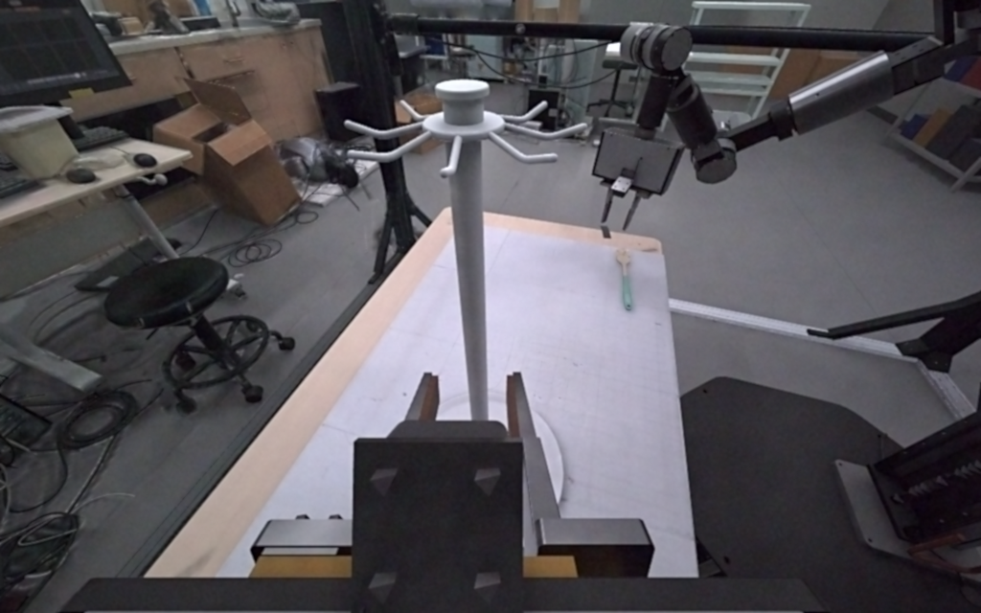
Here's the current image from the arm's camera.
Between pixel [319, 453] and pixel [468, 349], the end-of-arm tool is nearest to pixel [468, 349].
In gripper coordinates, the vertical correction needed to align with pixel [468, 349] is 37 millimeters down.
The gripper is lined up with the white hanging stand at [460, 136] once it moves 5 millimeters left and 109 millimeters up.
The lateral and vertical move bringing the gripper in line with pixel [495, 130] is 11 millimeters right and 112 millimeters up.
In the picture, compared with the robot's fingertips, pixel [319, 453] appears lower.
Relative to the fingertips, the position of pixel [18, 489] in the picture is lower.
